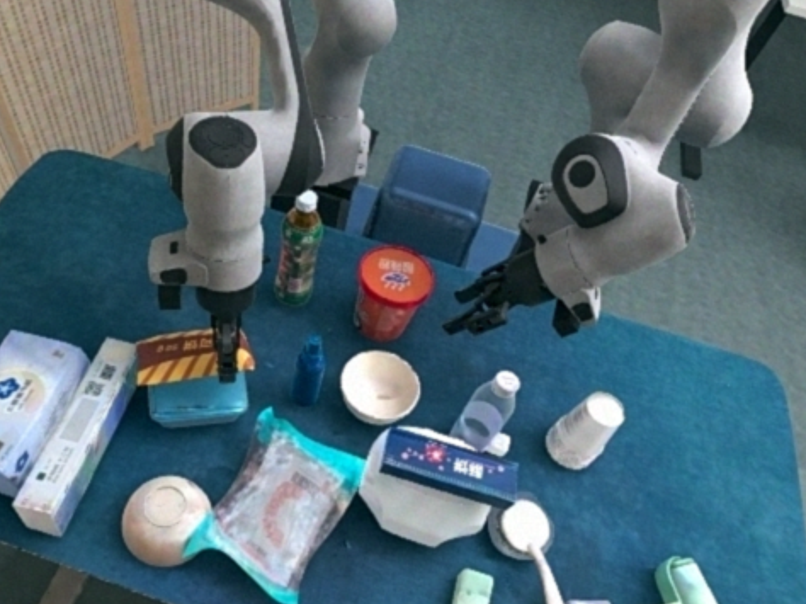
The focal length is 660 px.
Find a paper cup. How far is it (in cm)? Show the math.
Location: (580, 434)
Opposite edges: (566, 449), (617, 399)
Size in the image = sqrt((617 - 566)**2 + (449 - 399)**2) = 71 px
Physical size ~ 10.2 cm
Distance from the camera = focal length * physical size / size in the image = 660 * 10.2 / 71 = 94.8 cm
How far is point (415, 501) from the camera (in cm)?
83.1
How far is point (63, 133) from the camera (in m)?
2.08
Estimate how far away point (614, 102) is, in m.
1.00
